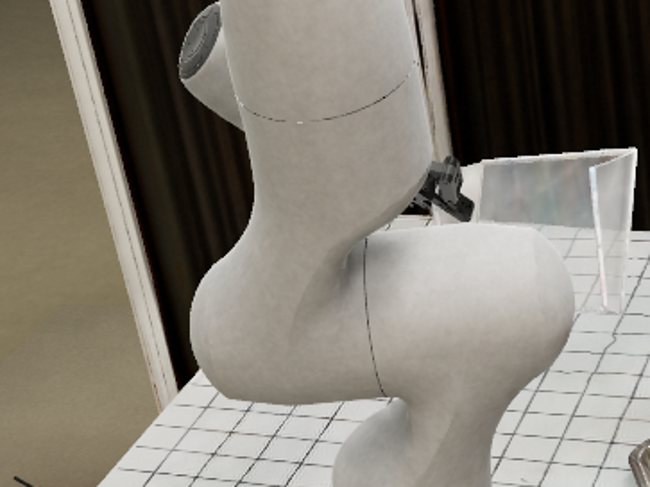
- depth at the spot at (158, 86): 6.9 feet
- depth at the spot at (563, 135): 7.3 feet
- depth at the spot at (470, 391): 3.5 feet
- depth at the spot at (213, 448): 5.4 feet
